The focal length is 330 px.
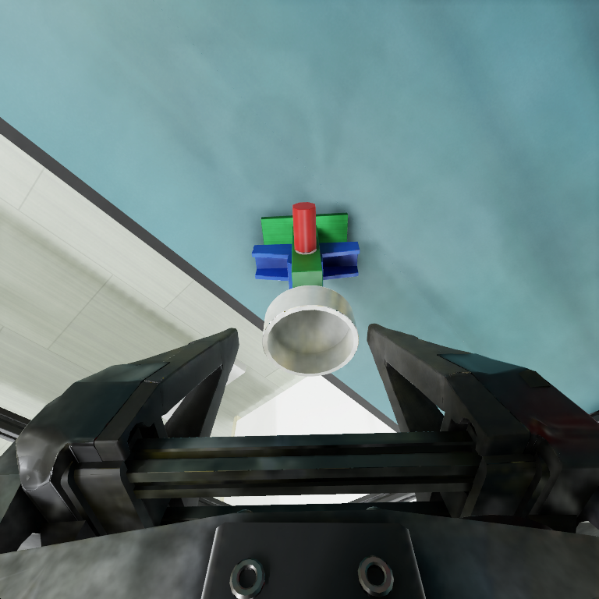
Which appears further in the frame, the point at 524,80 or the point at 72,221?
the point at 72,221

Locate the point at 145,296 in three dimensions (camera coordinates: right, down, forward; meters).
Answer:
(-0.538, -0.010, 1.165)

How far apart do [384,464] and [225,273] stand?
205 mm

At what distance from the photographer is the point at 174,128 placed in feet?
0.659

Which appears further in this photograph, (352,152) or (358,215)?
(358,215)

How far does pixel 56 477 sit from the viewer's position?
0.243 feet

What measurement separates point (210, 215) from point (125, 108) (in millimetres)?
76

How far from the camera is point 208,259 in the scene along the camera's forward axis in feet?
0.829

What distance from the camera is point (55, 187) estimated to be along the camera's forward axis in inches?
37.19

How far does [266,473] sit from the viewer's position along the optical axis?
7.9cm

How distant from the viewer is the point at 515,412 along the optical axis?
0.257 ft

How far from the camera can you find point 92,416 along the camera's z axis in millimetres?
82

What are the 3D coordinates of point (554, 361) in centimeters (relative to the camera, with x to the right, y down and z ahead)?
(24.4, 5.9, 31.9)

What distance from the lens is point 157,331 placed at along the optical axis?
4.124 ft

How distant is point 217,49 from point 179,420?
187mm

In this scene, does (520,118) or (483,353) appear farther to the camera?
(483,353)

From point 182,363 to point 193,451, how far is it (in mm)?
32
